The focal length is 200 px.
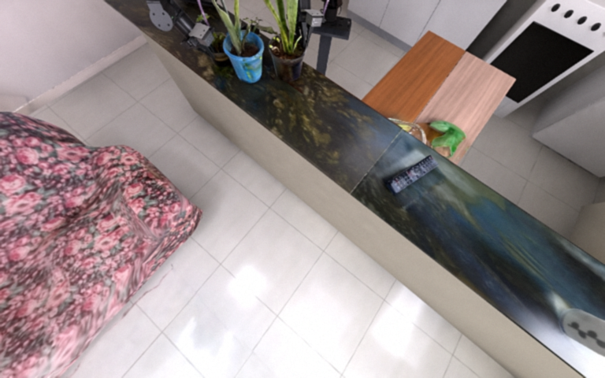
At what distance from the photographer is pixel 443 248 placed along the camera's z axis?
639 millimetres

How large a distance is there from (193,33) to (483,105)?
57.18 inches

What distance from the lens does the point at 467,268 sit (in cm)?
62.2

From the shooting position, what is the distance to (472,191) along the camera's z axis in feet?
2.314

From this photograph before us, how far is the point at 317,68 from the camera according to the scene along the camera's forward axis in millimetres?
1127

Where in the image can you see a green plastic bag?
(454, 142)

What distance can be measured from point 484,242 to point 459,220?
9.7 cm

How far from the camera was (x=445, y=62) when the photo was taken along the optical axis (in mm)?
1226

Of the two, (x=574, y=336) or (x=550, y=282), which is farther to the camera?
(x=550, y=282)

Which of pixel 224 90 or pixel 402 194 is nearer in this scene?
pixel 402 194

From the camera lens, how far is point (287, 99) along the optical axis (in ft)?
2.612

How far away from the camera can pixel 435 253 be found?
63.2 centimetres

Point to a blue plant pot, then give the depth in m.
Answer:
(243,51), 0.748 m

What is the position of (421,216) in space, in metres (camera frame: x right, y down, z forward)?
(0.392, 0.092, 0.668)

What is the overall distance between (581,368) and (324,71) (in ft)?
4.724

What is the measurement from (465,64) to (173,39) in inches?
62.61

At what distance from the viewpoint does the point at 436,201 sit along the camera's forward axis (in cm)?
68.7

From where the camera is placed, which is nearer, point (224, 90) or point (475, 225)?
point (475, 225)

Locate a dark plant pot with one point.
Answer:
(288, 57)

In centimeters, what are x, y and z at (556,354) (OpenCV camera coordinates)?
(70.6, 46.1, 56.1)

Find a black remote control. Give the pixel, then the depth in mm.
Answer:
(427, 166), 702 mm
